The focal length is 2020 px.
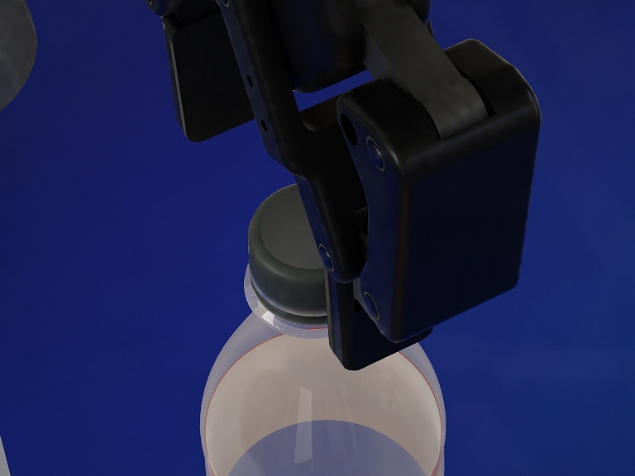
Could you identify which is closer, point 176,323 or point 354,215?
point 354,215

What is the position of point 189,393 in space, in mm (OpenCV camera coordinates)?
(-46, 56, 721)

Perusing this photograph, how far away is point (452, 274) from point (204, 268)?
15.96 inches

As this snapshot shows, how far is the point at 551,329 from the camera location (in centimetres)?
73.3

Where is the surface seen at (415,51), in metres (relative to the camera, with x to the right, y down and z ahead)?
(0.016, -0.031, 0.334)

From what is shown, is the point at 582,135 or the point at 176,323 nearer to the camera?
the point at 176,323

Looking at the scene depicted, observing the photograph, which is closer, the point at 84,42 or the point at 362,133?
the point at 362,133

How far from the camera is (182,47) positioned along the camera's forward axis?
0.434 metres

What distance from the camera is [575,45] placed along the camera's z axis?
818 mm

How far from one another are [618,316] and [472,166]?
41.7 cm

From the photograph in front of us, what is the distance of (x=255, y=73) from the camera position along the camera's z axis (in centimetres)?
36.0

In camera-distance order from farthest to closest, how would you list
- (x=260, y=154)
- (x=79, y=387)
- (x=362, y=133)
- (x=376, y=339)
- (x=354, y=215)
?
(x=260, y=154) → (x=79, y=387) → (x=376, y=339) → (x=354, y=215) → (x=362, y=133)

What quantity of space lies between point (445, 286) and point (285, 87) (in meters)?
0.046

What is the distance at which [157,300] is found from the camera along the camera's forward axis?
2.450 feet

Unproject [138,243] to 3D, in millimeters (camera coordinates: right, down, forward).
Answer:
(-68, 2, 763)

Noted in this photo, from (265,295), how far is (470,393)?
269 mm

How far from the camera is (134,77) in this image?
81.5 centimetres

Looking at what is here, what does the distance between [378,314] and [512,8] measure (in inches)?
19.02

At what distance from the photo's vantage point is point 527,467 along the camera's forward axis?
2.288 ft

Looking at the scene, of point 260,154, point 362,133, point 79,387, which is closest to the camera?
point 362,133

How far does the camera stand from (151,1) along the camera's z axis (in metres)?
0.426

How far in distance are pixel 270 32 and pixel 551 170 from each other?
43.2 centimetres

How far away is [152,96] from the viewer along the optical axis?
0.809 metres
